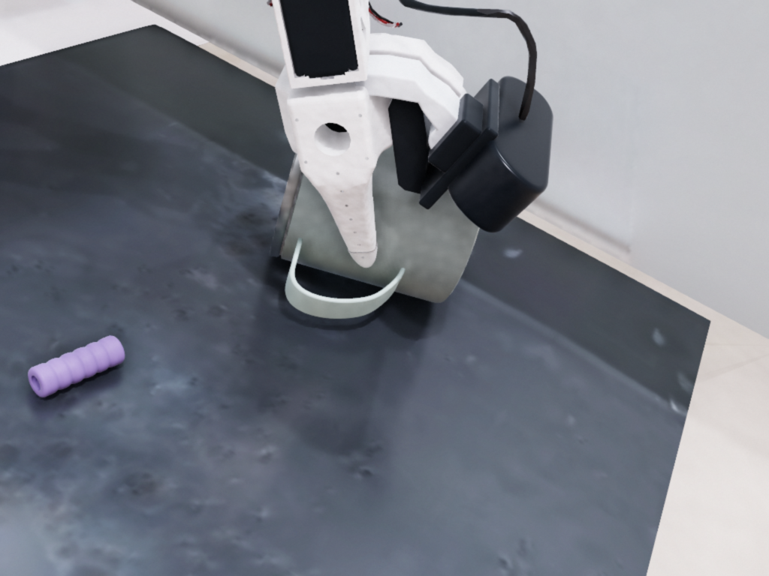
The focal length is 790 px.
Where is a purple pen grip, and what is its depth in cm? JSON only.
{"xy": [67, 374], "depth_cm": 31.1}
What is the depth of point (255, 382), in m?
0.353
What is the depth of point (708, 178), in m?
0.492
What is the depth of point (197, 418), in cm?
32.8
